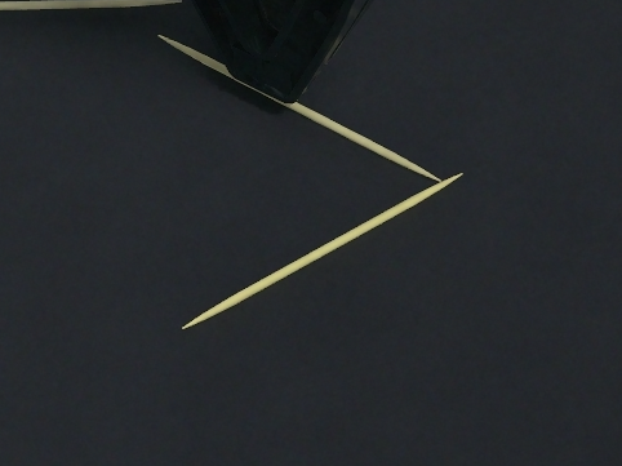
Q: Report the depth value at the point at (457, 207). In millimetres, please. Digits only.
A: 466
Q: If I'm looking through this camera, how far away is the toothpick located at (315, 118), in millimetres? Digits only.
A: 475
Q: distance from camera to the point at (478, 29), in millimetres? Digits only.
A: 495
